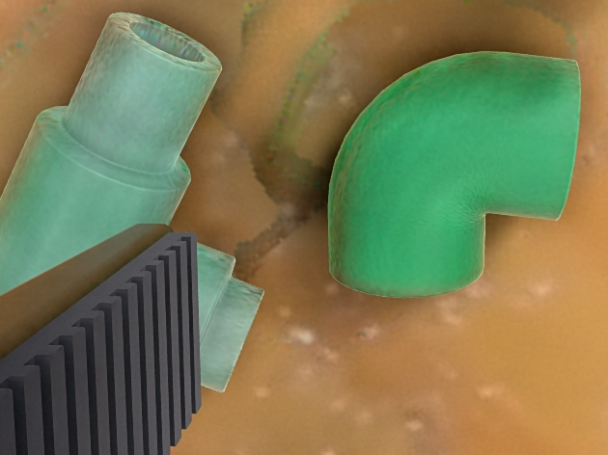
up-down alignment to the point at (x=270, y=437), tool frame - down 5cm
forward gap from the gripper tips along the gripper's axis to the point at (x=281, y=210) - 7cm
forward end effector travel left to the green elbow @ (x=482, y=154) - 4cm
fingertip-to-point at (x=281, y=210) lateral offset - left 3cm
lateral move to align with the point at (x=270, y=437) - left 3cm
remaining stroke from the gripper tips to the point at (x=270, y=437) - 8cm
